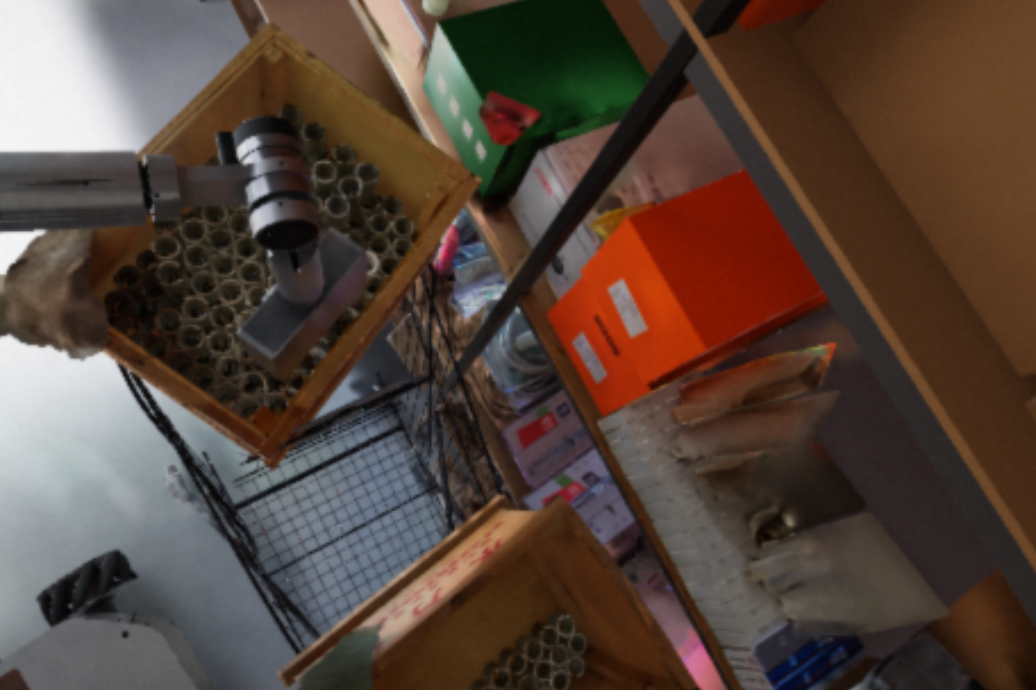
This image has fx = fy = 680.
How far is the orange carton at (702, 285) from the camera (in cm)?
67.1
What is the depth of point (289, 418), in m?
0.717
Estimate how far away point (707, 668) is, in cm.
124.9
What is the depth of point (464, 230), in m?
1.430
